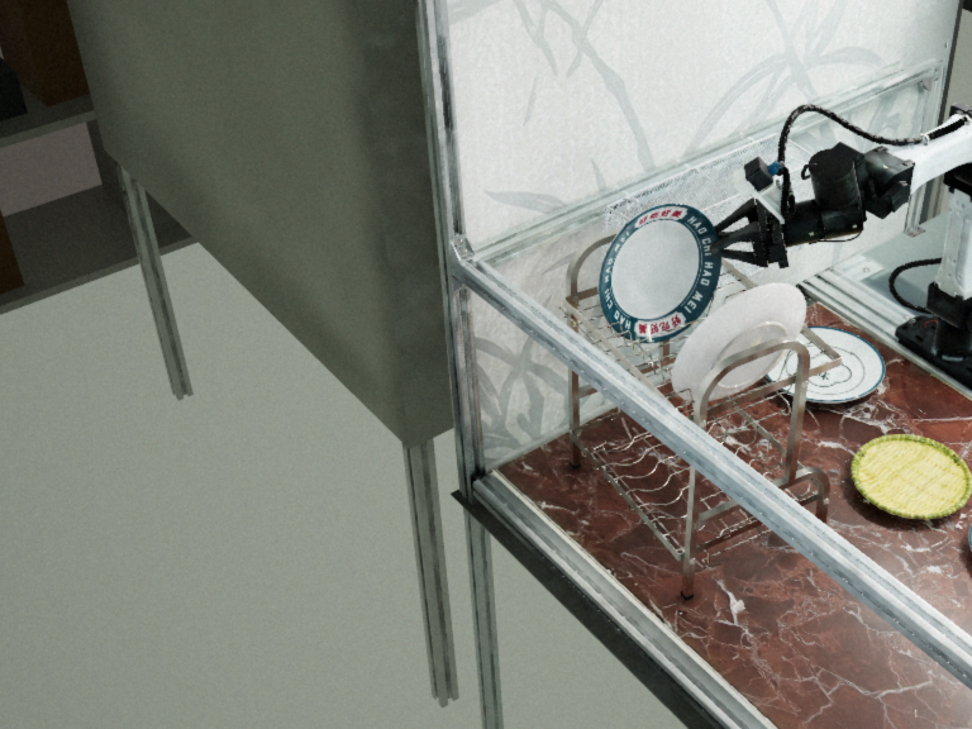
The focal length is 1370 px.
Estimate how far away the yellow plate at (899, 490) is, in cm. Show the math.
Physical size ≈ 18.1 cm
Edge pixels: (851, 461), (971, 491)
Apparent size = √((971 − 851)² + (491 − 461)²) = 124 px
Depth = focal length × physical size ÷ apparent size = 1370 × 18.1 ÷ 124 = 200.0 cm
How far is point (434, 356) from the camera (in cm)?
215.9
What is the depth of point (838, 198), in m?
1.798
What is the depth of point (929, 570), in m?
1.934
